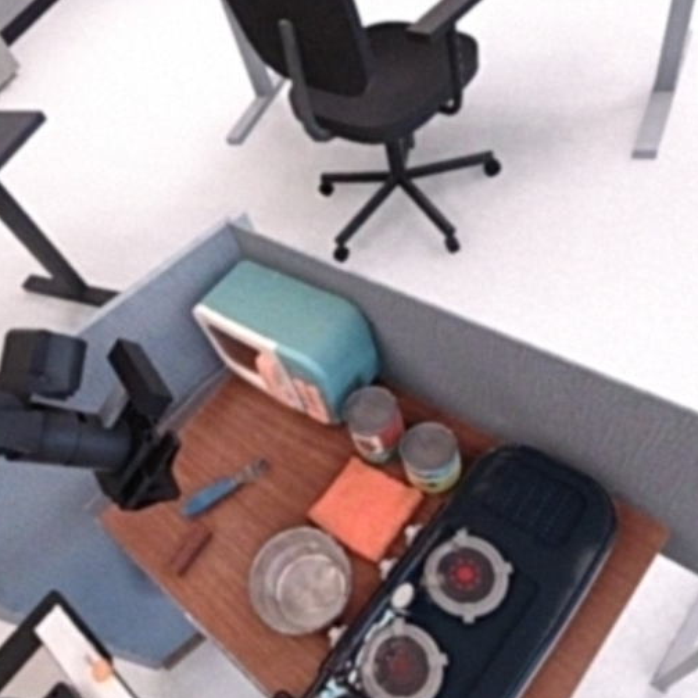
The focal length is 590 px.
The silver metal pot at (294, 589) is how far from the camera? Use a full sentence.
Answer:
Seen from the camera, the silver metal pot at (294, 589) lies at a depth of 664 mm.
Which is nearest the camera out of the orange cloth at (371, 498) and the black toy stove at (416, 675)? Use a full sentence.
Answer:
Depth-wise, of the orange cloth at (371, 498) and the black toy stove at (416, 675), the nearer is the black toy stove.
5000 mm — is the surface at (40, 236) closer than that to the camera? Return a boolean.
Answer:
true
Which is farther away in this picture, the surface at (664, 222) or the tomato sauce can at (368, 416)? Use a full sentence.
Answer:
Of the surface at (664, 222) and the tomato sauce can at (368, 416), the camera is farther from the surface at (664, 222).
What distance is the surface at (86, 286) from the camera at? Use a full sentence.
Answer:
Looking through the camera, the surface at (86, 286) is about 2227 mm away.
